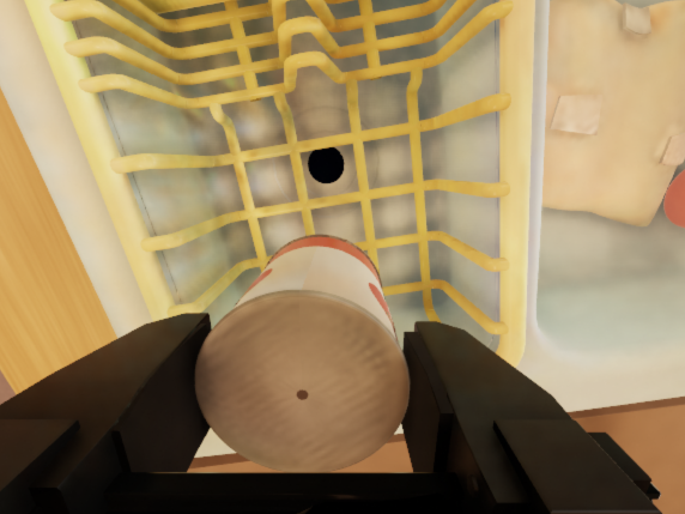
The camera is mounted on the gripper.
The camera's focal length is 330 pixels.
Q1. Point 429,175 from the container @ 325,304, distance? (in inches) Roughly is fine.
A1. 5 inches

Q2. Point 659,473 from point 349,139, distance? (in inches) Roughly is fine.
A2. 16 inches

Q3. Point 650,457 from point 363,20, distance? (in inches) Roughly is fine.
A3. 16 inches

